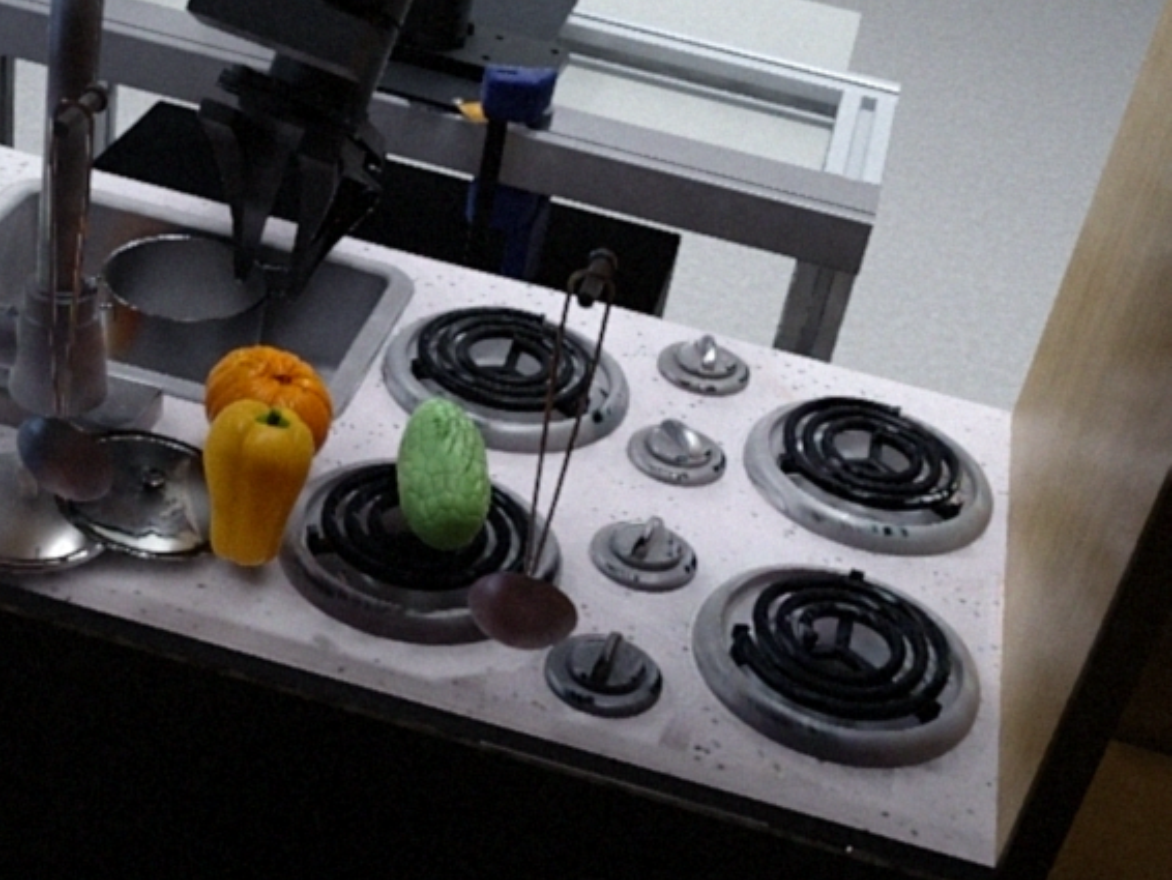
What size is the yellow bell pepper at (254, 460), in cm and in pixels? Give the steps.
Physical size ≈ 7.1 cm
Opposite edges: (223, 556), (273, 405)
Size in pixels = √((273 − 223)² + (556 − 405)²) = 159 px
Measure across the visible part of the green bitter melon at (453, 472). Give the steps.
Physical size ≈ 4.1 cm
Opposite edges: (397, 478), (488, 469)
Size in pixels = √((488 − 397)² + (478 − 469)²) = 91 px
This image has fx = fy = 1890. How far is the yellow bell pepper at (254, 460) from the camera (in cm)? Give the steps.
Depth = focal length × physical size ÷ size in pixels = 1890 × 7.1 ÷ 159 = 84.4 cm
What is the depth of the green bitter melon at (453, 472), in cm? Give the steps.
Depth = focal length × physical size ÷ size in pixels = 1890 × 4.1 ÷ 91 = 85.2 cm
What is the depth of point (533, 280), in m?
1.38
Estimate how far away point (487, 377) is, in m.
0.99
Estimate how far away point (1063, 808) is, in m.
0.75
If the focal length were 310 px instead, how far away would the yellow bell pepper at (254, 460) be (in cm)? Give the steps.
Depth = focal length × physical size ÷ size in pixels = 310 × 7.1 ÷ 159 = 13.8 cm
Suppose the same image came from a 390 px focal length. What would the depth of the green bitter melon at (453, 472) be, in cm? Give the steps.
Depth = focal length × physical size ÷ size in pixels = 390 × 4.1 ÷ 91 = 17.6 cm
